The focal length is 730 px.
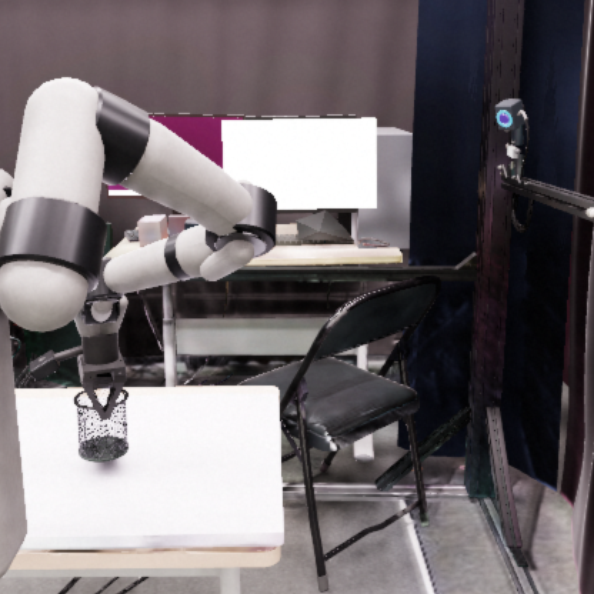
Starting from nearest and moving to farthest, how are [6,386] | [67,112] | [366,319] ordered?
1. [67,112]
2. [6,386]
3. [366,319]

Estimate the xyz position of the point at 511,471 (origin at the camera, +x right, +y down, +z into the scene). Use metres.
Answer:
(0.709, 0.574, 2.526)

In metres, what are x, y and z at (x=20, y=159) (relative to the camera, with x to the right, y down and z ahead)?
(-0.262, -0.130, 0.674)

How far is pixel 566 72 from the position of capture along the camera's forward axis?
6.552 ft

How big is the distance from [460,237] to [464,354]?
383mm

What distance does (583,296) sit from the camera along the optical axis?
2.048 m

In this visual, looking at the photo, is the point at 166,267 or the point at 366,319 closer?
the point at 166,267

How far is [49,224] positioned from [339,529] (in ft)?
5.805

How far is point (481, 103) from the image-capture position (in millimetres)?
2134

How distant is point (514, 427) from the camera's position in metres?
2.417

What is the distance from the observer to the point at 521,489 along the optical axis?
2.424 metres

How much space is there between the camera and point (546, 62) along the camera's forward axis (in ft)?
6.641

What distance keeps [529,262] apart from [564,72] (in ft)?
1.833

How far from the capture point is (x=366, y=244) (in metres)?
2.436

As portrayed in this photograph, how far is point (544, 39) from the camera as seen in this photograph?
2011 millimetres

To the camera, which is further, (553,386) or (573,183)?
(553,386)

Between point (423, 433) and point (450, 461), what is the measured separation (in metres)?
0.202
